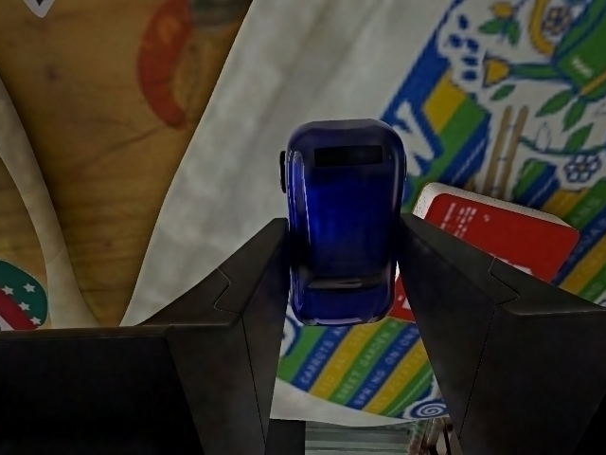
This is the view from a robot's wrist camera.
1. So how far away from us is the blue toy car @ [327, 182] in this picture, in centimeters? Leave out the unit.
8.6
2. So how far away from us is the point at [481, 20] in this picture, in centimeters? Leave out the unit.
14.3
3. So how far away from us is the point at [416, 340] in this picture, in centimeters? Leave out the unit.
22.3
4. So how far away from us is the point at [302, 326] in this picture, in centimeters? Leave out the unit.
22.0
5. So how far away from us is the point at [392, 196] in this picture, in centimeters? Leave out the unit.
8.9
